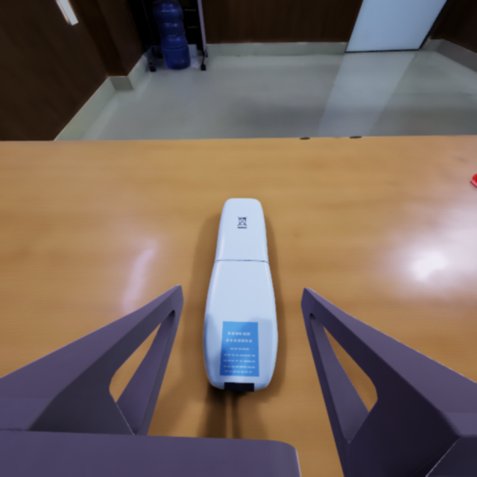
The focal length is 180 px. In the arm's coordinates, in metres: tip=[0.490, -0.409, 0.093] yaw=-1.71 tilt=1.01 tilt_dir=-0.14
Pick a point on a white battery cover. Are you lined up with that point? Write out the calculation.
White battery cover: pixel (244, 239)
Where the gripper would land, going straight down: (241, 301)
Gap right in the image ≈ 0.002 m
Gap up in the image ≈ 0.050 m
Image right, in the arm's axes = (cos(yaw), sin(yaw)) = (cos(-1.71), sin(-1.71)) = (-0.139, -0.990)
Image up, in the arm's axes = (-sin(yaw), cos(yaw)) = (0.990, -0.139)
Move = gap right · image right + gap up · image up = 0.002 · (-0.139, -0.990) + 0.050 · (0.990, -0.139) = (0.049, -0.009) m
Goal = tip + move = (0.490, -0.409) + (0.049, -0.009) = (0.539, -0.418) m
Length of the move = √(0.049² + (-0.009)²) = 0.050 m
Lined up (within 0.02 m)? 0.050 ≥ 0.02, so no
